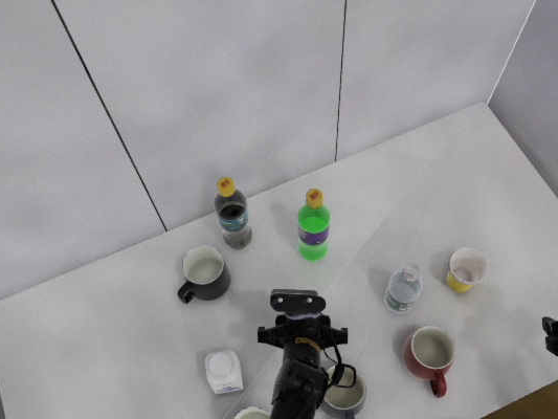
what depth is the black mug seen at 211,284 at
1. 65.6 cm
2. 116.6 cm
2.
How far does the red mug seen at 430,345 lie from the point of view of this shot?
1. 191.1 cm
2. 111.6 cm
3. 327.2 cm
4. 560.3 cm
2.
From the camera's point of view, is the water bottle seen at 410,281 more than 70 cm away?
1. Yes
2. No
1.
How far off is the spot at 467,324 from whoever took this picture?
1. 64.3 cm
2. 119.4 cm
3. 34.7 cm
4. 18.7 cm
2.
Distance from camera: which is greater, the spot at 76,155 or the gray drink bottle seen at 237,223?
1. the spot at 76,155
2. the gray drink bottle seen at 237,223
2.
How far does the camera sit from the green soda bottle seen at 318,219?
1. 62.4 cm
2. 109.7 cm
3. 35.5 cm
2.
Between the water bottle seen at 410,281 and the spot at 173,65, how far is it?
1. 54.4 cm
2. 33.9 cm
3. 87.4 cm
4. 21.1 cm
1.
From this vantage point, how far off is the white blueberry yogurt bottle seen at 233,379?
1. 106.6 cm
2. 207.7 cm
1.
